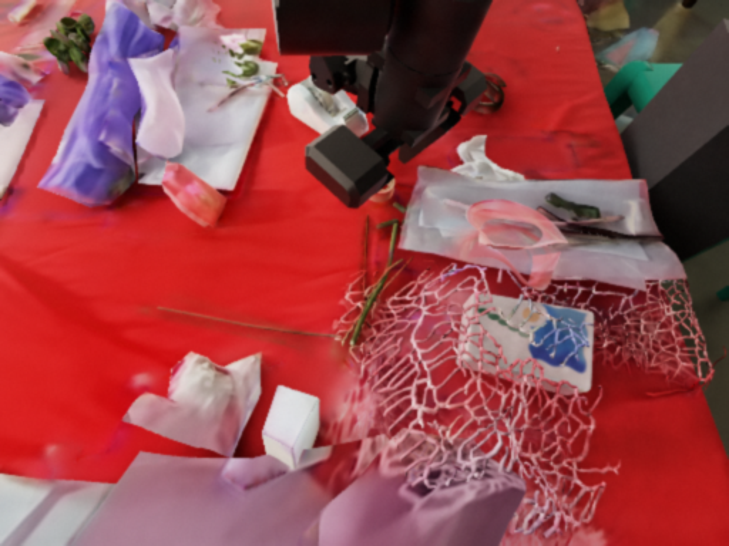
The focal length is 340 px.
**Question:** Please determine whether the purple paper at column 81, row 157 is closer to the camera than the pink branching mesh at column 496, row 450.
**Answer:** No

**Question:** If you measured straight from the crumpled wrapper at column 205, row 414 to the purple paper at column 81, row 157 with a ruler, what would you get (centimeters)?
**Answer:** 31.7

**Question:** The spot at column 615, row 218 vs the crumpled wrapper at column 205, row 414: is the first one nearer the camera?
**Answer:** No

